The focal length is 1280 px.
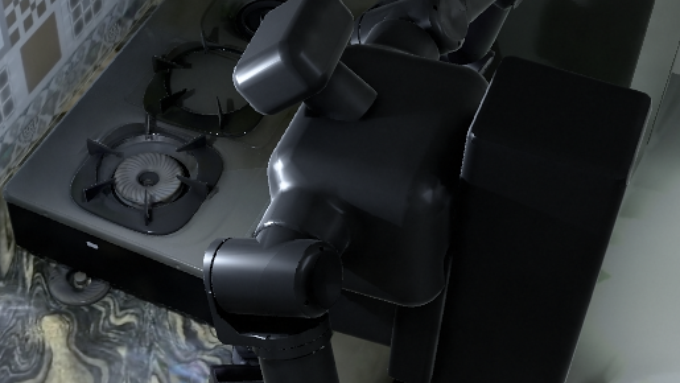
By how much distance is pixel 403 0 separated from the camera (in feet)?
5.574

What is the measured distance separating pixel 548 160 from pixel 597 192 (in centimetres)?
6.2

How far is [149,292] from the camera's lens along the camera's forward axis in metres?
2.091

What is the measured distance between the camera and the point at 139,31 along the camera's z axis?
234.0 cm

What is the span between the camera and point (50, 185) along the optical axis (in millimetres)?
2083

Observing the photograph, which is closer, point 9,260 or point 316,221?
point 316,221

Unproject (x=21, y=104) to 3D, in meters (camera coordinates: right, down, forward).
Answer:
(-0.565, -0.153, 2.273)

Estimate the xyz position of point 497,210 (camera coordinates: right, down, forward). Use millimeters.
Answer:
(178, 22, 1454)

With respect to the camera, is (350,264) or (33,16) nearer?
(350,264)

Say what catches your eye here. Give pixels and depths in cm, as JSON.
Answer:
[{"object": "black pan support", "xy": [104, 209], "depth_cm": 204.3}]

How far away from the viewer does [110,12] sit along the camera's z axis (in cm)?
247.4

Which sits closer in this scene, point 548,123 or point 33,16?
point 548,123

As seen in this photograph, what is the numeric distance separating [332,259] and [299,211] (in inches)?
2.70

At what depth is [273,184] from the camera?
58.69 inches

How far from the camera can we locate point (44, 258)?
7.196 feet

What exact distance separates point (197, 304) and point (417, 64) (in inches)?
26.60

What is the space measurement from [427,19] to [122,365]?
0.792 meters

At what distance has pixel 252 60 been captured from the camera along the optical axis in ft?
4.805
